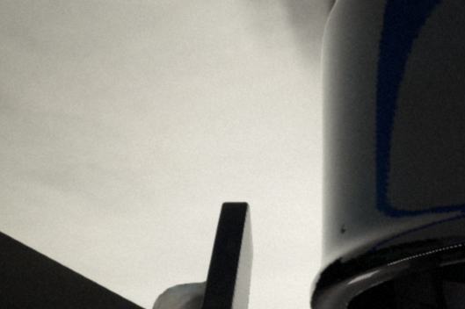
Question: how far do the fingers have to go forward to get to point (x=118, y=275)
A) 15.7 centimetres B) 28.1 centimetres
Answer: A)

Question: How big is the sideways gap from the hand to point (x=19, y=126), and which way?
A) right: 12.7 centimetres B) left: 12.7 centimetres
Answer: B)

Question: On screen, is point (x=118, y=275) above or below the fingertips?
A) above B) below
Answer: B)

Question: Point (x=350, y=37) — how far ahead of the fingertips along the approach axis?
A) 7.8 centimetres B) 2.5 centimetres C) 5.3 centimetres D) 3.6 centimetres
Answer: B)

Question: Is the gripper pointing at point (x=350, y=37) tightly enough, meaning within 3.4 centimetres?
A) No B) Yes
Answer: A)

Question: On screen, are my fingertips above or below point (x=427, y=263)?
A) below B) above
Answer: B)

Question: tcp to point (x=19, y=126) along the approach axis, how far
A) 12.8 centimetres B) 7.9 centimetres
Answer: B)

